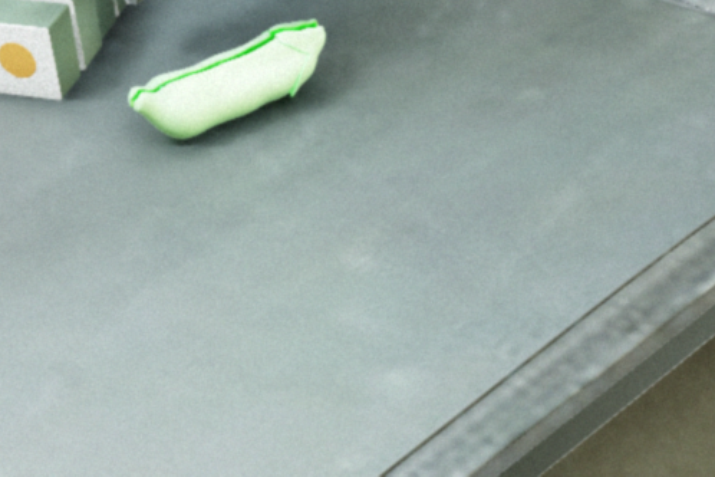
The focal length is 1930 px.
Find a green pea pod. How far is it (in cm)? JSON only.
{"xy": [223, 95], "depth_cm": 80.7}
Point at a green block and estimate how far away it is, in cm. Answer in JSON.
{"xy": [81, 16], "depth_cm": 86.0}
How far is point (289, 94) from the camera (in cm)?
83.7
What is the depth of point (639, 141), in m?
0.78
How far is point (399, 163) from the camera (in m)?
0.79
